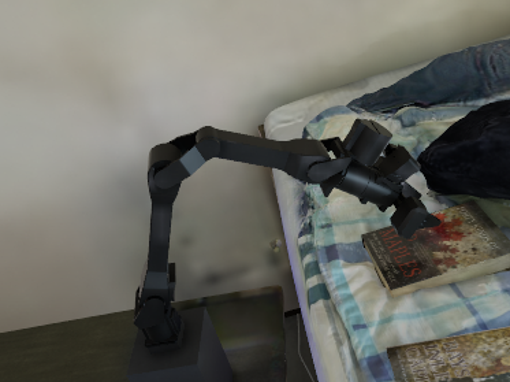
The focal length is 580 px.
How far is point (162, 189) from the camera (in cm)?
93.6
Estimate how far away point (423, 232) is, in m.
1.13
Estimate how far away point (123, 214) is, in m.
2.08
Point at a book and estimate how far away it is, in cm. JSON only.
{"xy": [431, 264], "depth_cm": 105.1}
